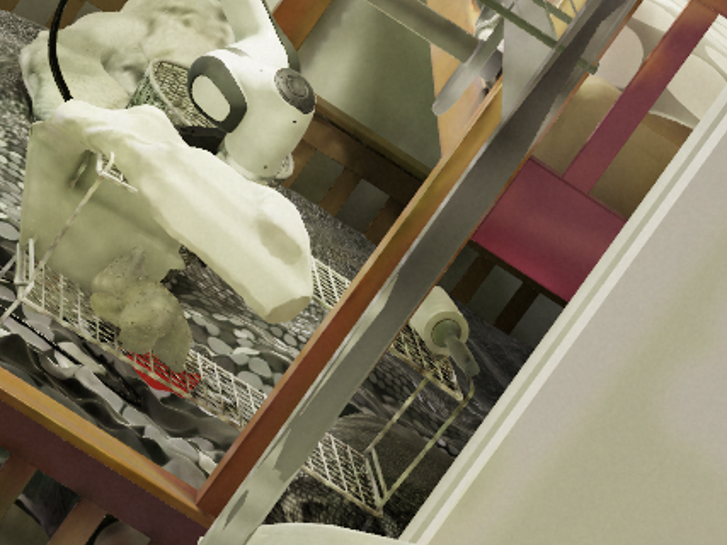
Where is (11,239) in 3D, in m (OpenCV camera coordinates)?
(-0.510, -0.048, 4.541)

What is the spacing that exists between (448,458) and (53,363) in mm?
614

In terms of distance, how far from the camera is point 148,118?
3937 millimetres

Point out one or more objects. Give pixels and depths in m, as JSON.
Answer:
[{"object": "white wire rack", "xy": [21, 288], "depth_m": 3.909}, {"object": "white roll", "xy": [438, 338], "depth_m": 4.095}, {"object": "plush toy", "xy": [114, 286], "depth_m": 4.042}]

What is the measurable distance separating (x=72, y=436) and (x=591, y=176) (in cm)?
68.2

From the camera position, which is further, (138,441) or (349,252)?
(349,252)

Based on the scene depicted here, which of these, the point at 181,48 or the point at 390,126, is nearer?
the point at 181,48

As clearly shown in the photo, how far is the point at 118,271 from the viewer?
13.252 feet

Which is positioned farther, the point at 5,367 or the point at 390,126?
the point at 390,126

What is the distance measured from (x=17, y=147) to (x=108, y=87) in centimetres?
33.0

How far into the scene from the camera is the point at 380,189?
5.762m

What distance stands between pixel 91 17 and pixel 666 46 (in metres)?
2.146

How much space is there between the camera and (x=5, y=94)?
5174 mm

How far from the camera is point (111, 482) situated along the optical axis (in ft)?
12.252

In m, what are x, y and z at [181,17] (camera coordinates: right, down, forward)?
(-0.318, -0.445, 5.482)

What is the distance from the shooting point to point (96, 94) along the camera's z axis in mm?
5180

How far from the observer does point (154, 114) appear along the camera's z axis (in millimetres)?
3946

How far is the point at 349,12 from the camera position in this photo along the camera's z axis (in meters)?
5.804
